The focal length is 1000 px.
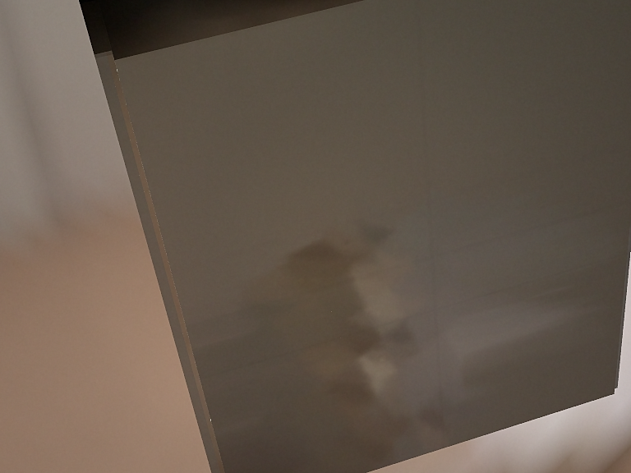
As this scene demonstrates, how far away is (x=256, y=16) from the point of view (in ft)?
11.12

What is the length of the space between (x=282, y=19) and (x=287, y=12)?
30mm

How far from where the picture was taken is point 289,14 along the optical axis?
3420mm

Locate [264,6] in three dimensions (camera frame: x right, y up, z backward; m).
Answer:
(-0.170, 0.774, -3.378)

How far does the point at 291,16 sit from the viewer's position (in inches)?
134.91

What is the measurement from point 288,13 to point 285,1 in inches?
1.84

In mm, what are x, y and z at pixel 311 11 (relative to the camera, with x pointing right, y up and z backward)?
(-13, 771, -3438)

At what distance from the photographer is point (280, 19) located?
3.42 metres

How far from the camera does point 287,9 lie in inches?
134.13

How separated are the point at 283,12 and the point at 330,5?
0.547 feet

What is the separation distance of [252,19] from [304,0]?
0.19m

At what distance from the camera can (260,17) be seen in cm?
339.5

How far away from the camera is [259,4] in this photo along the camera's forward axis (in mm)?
3367

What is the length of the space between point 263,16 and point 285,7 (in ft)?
0.27

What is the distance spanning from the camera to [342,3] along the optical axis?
3.45 m

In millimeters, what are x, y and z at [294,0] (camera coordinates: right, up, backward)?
(-71, 800, -3396)

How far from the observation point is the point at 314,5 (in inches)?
134.93

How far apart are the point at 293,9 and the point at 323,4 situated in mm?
105
